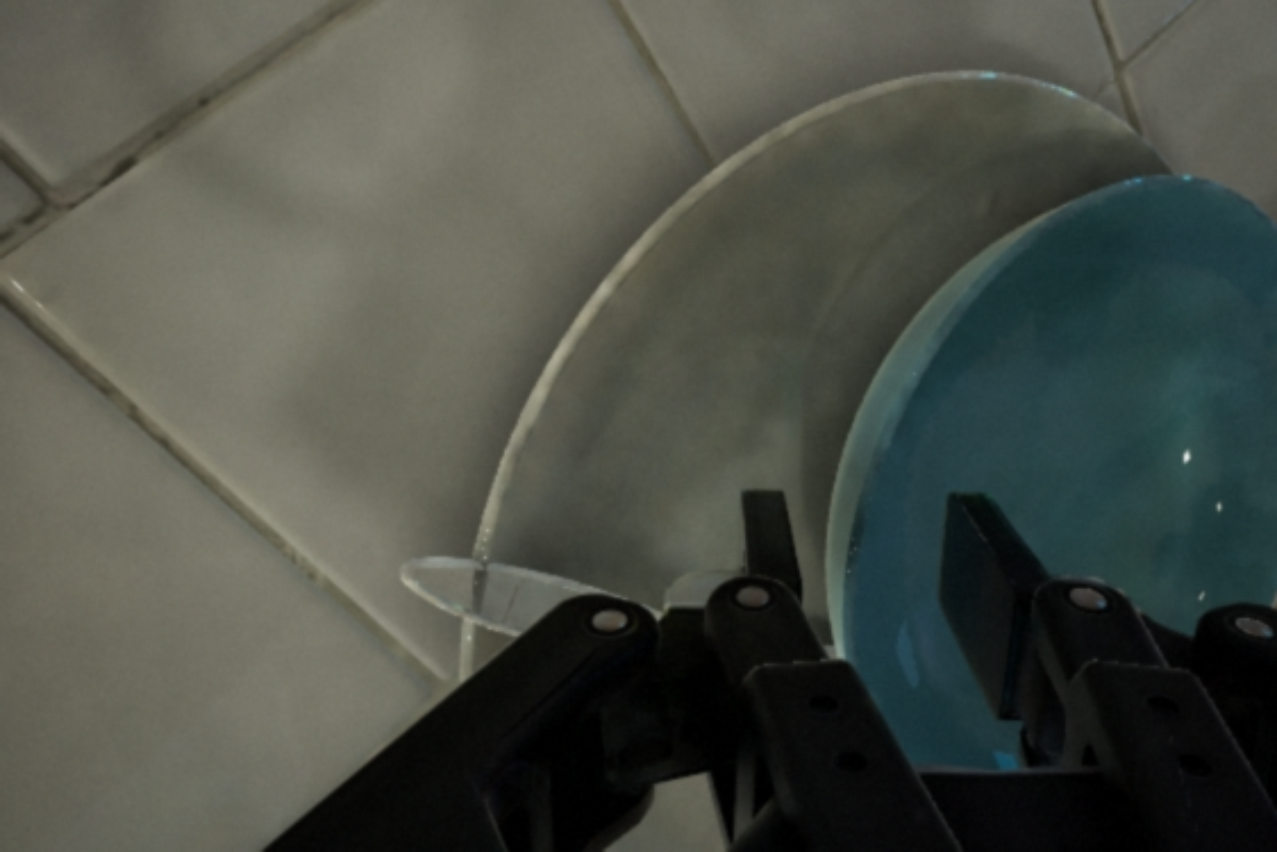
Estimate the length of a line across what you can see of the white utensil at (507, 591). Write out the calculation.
True size: about 1.1 cm
Edge pixels: (499, 631), (513, 566)
Size in the image = sqrt((513 - 499)^2 + (631 - 566)^2) = 66 px
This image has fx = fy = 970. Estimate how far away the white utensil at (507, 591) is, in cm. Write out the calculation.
Depth = focal length * true size / size in the image = 970 * 1.1 / 66 = 16.2 cm
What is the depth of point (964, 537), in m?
0.16
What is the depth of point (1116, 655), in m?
0.12
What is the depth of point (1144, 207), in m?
0.20
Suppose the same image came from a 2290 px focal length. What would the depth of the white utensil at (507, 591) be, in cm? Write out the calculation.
Depth = focal length * true size / size in the image = 2290 * 1.1 / 66 = 38.2 cm
